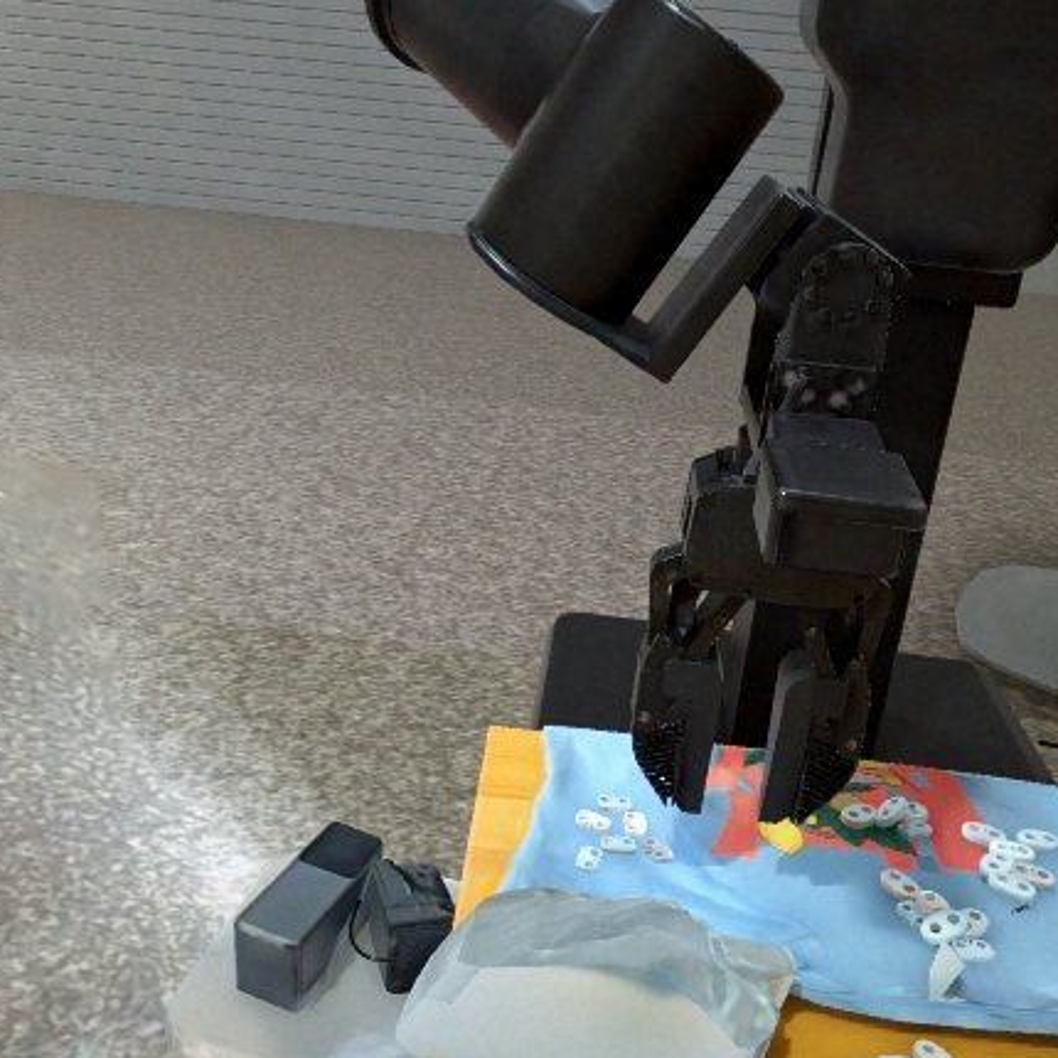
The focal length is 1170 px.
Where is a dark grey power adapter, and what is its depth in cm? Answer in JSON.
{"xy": [289, 921], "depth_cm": 80.8}
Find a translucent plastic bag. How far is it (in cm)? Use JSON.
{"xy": [675, 1029], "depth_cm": 45.3}
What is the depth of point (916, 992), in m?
0.517
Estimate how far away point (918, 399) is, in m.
1.083
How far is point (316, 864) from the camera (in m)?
0.862
